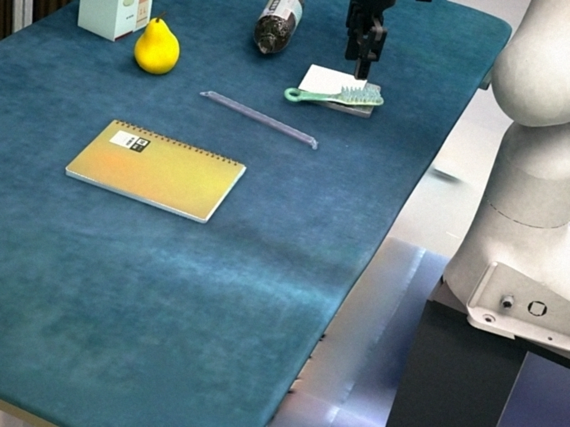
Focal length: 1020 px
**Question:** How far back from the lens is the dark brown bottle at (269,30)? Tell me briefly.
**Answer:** Close to 1.76 meters.

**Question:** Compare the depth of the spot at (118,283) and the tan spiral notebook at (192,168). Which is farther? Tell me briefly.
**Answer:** the tan spiral notebook at (192,168)

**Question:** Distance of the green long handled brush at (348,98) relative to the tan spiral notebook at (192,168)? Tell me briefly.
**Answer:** roughly 0.34 meters

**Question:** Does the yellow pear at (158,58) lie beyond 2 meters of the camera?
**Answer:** no

